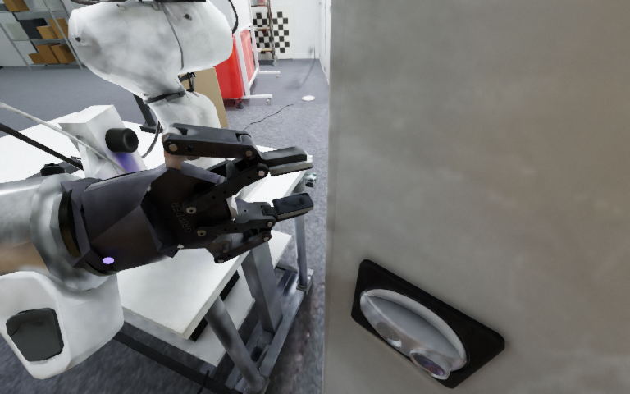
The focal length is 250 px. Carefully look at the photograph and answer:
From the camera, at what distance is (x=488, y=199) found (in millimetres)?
98

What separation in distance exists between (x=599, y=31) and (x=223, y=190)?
0.188m

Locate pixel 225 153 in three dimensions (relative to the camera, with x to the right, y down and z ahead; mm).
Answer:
(-62, -30, 171)

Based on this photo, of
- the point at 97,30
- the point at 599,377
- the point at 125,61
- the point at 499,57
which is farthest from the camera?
the point at 125,61

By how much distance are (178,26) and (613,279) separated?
547 millimetres

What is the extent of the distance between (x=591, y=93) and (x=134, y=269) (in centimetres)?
64.0

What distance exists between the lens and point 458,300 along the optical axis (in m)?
0.136

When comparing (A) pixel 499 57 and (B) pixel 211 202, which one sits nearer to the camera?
(A) pixel 499 57

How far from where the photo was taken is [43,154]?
33.75 inches

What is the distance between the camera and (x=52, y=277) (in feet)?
0.492

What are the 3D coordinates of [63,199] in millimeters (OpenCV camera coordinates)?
(-159, 2, 155)

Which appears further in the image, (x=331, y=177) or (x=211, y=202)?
(x=211, y=202)

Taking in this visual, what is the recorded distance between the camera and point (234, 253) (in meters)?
0.236

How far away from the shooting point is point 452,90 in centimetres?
8.7

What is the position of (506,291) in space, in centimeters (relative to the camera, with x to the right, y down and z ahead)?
(8.9, 4.4, 11.5)

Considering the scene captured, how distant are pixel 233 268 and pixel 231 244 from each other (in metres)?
0.299

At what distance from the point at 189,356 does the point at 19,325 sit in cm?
113.8

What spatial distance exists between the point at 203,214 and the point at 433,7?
19.0 centimetres

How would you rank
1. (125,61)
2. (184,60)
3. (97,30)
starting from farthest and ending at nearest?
(184,60) > (125,61) > (97,30)

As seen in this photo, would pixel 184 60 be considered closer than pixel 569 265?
No

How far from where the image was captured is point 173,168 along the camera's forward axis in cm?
17.3

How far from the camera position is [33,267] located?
14.4 cm

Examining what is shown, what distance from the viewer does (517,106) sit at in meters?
0.078
